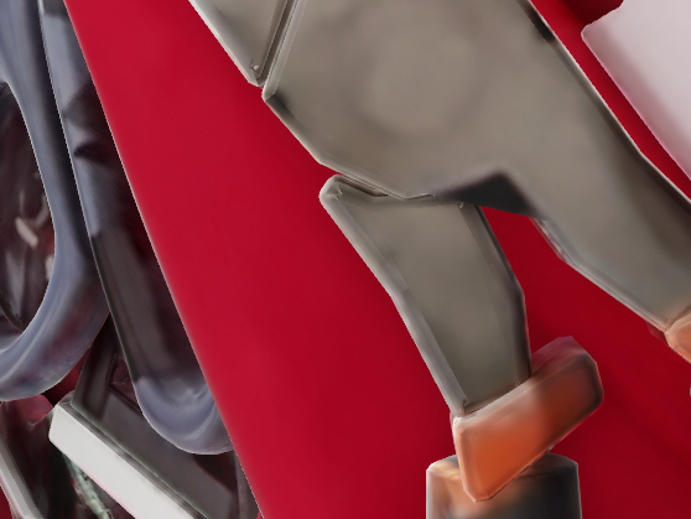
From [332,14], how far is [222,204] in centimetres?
5.3

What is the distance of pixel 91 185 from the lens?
8.17 inches

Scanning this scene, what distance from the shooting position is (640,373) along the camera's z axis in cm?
13.7

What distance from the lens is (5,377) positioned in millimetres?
214

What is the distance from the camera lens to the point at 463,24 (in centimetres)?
9.8

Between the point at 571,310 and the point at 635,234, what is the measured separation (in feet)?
0.131

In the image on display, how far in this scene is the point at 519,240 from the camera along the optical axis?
142 millimetres

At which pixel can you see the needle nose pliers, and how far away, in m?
(479, 104), 0.098 m

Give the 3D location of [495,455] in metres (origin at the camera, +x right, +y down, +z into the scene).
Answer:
(0.010, 0.012, 0.099)

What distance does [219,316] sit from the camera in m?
0.152

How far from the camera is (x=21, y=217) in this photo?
22.6cm

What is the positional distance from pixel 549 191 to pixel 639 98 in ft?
0.229

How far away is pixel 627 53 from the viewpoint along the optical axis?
0.543 ft

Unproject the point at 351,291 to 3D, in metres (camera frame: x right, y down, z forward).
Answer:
(0.001, 0.003, 0.143)

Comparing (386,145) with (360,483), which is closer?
(386,145)

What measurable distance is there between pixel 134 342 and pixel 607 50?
72 millimetres
